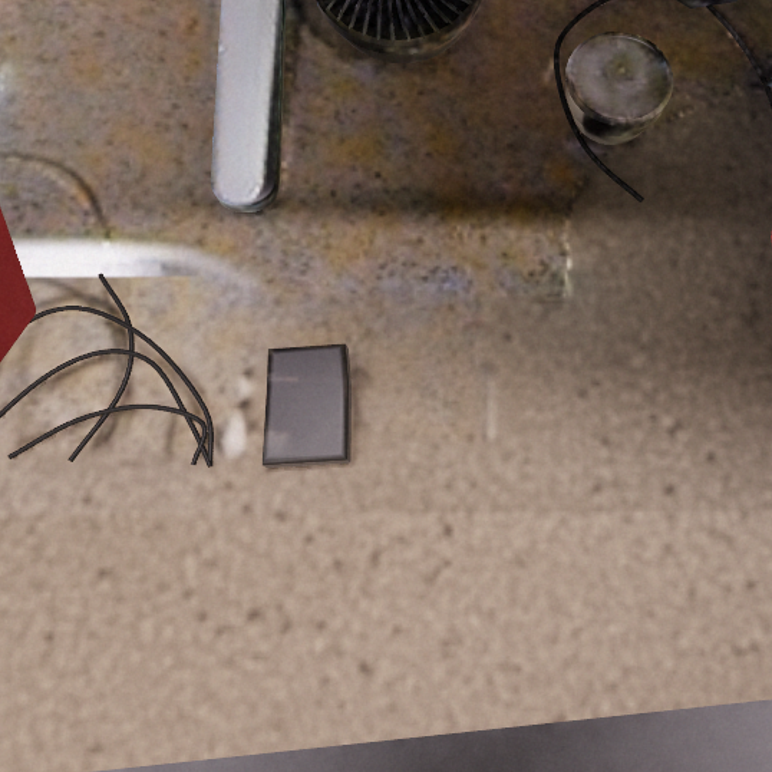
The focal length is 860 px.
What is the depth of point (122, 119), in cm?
100.3
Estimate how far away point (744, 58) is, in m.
1.04
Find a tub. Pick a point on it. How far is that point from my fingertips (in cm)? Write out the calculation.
Where the fingertips would meet: pixel (399, 154), depth ≈ 10.6 cm
Tub: pixel (637, 75), depth ≈ 95.3 cm
Forward = object depth - fingertip depth = 95.3 - 10.6 = 84.7 cm
Right of the fingertips ≈ 18.8 cm
Down from the fingertips ≈ -25.4 cm
Total distance = √(forward² + right² + down²) = √(84.7² + 18.8² + (-25.4)²) = 90.4 cm
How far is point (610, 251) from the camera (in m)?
0.97
